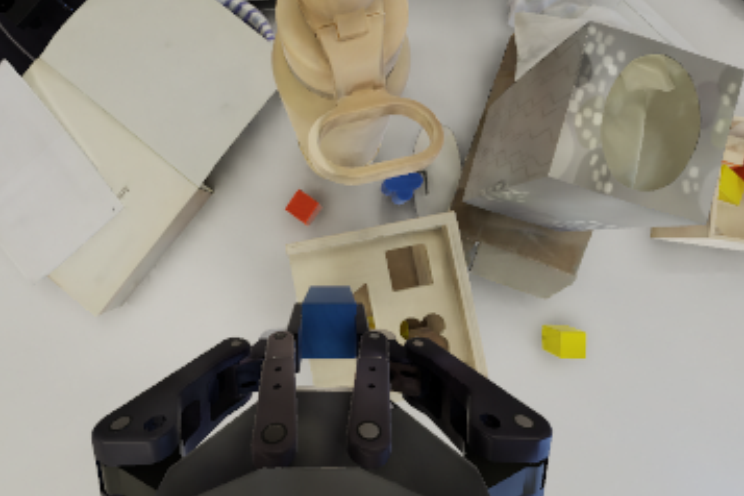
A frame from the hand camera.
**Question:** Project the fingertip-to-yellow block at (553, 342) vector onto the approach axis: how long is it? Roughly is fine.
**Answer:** about 6 inches

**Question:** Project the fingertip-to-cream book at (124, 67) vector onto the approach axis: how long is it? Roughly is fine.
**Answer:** about 8 inches

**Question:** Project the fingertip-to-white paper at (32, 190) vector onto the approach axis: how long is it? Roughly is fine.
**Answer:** about 7 inches

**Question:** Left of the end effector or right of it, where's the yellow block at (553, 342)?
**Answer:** right

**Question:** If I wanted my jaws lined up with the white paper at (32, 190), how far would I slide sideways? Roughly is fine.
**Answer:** 13 inches to the left

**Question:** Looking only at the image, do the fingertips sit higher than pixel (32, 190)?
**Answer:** no

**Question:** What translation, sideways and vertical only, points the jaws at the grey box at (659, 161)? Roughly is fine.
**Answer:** 9 inches to the right, then 4 inches up

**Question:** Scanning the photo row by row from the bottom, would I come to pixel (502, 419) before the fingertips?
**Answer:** yes

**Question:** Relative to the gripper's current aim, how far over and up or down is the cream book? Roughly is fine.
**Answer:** 9 inches to the left, then 8 inches up

